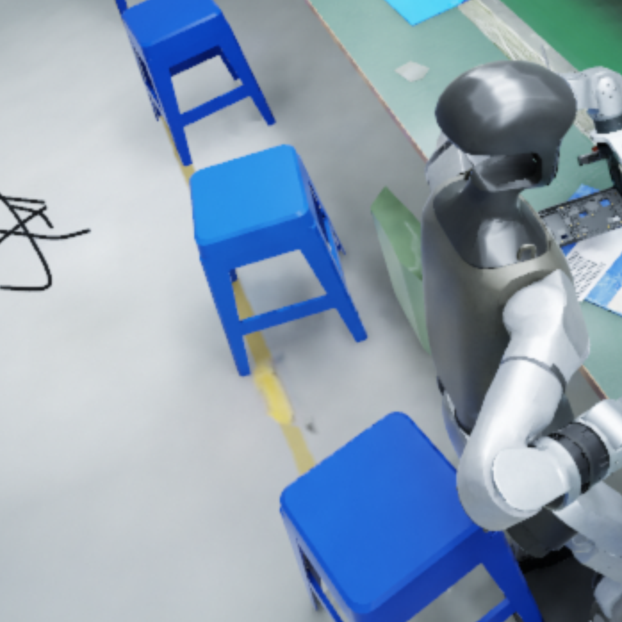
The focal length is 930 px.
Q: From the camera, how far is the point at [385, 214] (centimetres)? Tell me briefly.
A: 215 centimetres from the camera.
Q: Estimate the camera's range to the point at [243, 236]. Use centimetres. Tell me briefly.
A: About 210 centimetres.
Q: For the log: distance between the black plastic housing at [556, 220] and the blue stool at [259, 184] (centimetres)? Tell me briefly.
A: Around 92 centimetres, point to point.
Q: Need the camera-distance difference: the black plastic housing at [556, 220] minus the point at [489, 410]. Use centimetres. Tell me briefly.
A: Close to 53 centimetres.
